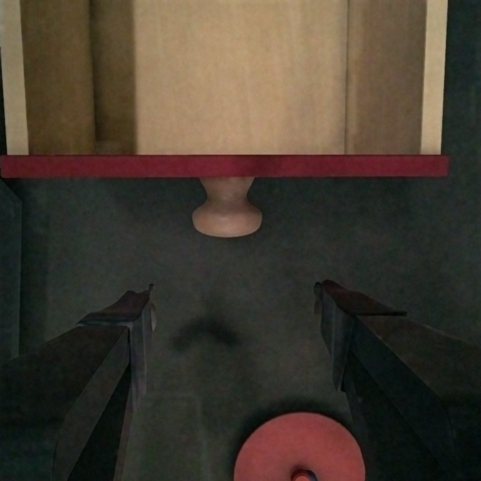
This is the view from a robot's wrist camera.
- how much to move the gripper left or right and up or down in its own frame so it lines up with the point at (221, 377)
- left by 0.004 m / down by 0.089 m
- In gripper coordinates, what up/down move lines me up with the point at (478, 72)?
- up by 0.035 m
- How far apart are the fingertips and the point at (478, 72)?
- 0.161 m
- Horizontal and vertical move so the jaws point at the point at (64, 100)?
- left by 0.052 m / up by 0.042 m
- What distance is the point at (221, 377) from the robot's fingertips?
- 0.108 m
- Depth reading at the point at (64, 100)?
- 0.169 m
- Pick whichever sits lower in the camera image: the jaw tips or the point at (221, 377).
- the point at (221, 377)
